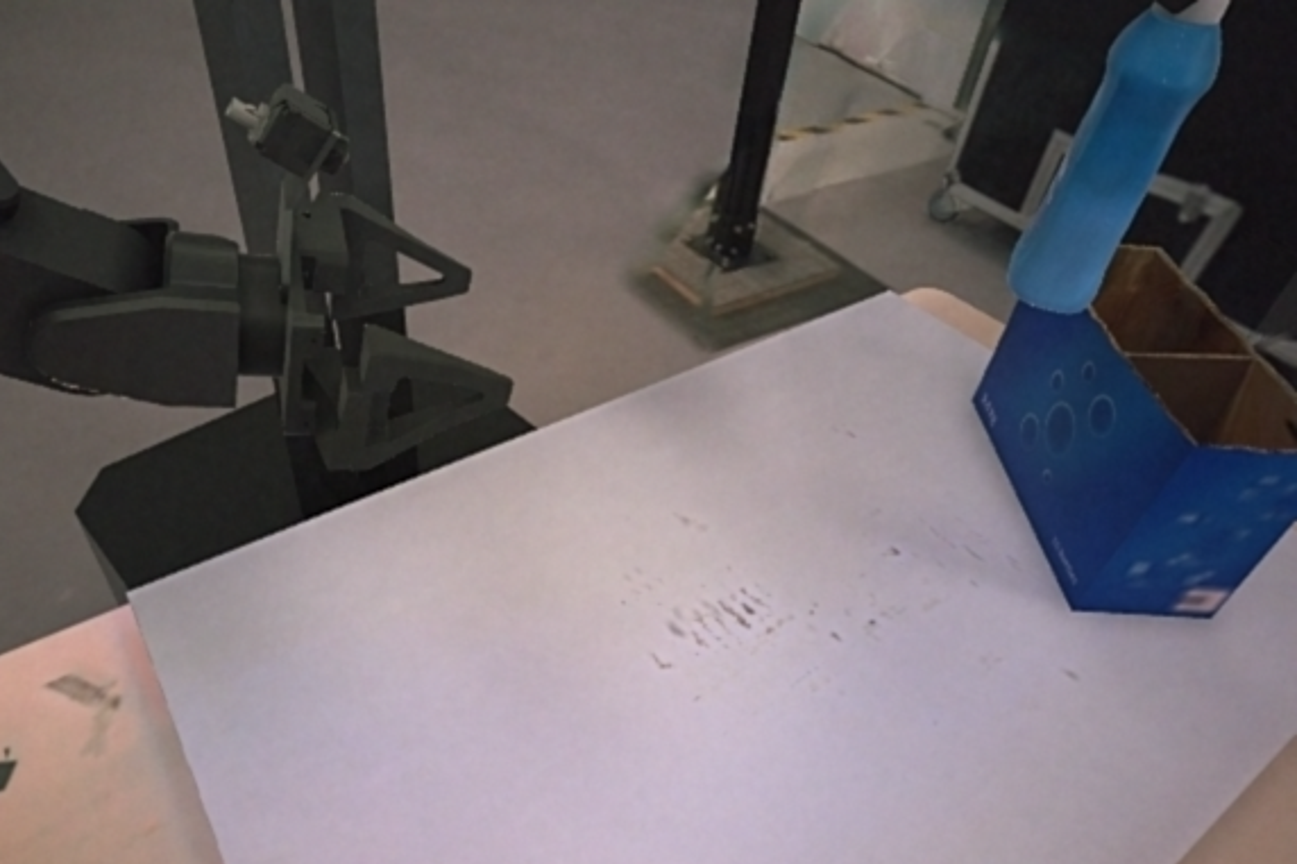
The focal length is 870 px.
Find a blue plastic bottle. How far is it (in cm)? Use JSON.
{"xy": [1182, 66], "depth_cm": 45.3}
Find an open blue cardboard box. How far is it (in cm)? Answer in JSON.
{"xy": [1080, 425], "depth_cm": 62.3}
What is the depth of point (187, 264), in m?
0.37
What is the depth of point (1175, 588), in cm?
60.2
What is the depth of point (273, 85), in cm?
77.6
